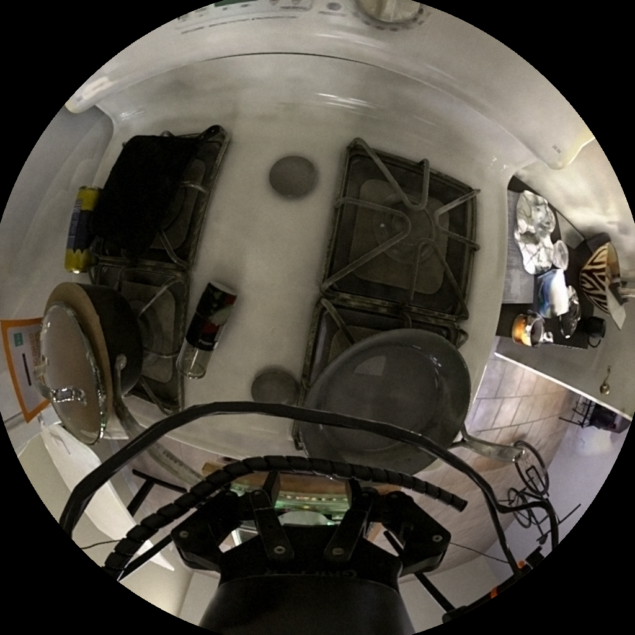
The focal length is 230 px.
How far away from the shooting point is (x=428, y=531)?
0.068 metres

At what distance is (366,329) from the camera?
30.8cm

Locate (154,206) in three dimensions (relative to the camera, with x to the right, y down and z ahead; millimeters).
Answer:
(-208, -141, 215)

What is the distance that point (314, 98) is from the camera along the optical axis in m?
0.220

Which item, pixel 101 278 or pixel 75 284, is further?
pixel 101 278

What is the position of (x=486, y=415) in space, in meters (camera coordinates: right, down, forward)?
(1.351, 0.781, 1.356)

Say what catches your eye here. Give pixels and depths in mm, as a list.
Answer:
- glass lid (70, 363): 128 mm
- black potholder (148, 178): 209 mm
- grate (403, 306): 264 mm
- wavy-edged silver-white sheet (534, 220): 386 mm
- spice jar (199, 328): 238 mm

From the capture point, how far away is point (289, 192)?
0.255 m

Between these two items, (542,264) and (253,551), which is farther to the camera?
(542,264)

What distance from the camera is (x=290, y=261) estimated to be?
0.905 ft

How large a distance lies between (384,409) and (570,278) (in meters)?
0.895

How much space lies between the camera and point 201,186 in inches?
9.20

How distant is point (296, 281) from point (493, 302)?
0.977ft

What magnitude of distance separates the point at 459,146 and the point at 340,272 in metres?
0.300

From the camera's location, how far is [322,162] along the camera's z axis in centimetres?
25.9

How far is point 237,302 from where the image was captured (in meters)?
0.280

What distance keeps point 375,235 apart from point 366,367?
17.4cm

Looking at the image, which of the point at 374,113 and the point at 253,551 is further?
the point at 374,113
